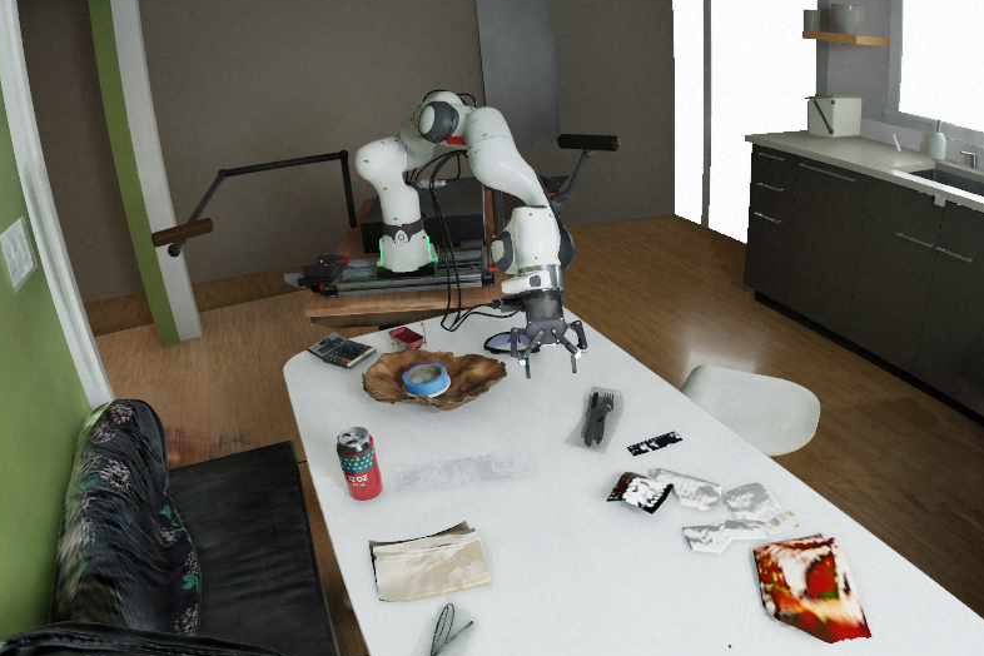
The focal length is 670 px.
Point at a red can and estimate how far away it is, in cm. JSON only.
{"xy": [358, 481], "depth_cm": 109.4}
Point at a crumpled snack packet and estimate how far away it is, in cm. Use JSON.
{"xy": [825, 607], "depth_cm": 79.2}
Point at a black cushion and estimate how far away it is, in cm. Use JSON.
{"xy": [124, 542], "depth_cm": 108.5}
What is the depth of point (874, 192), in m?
2.486
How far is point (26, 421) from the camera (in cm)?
108.3
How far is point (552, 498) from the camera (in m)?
1.097
